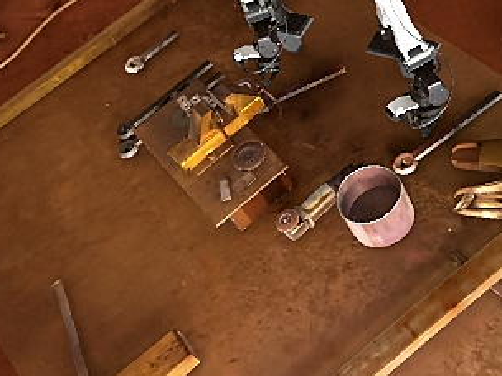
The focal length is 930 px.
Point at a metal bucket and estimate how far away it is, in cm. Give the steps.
Position in the image: (375, 213)
Opposite edges: (356, 170), (393, 243)
Span in the image = √((393 − 356)² + (243 − 170)²) = 82 px
Real span ≈ 22.2 cm
Depth = focal length × real span ÷ span in the image = 930 × 22.2 ÷ 82 = 251.8 cm
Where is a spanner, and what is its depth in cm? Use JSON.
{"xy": [436, 139], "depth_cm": 259.4}
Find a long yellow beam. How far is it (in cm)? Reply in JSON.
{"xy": [9, 114], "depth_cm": 333.6}
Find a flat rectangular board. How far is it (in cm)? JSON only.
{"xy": [243, 205], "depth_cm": 263.6}
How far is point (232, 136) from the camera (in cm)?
274.8
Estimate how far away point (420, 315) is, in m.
2.266
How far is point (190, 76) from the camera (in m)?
3.120
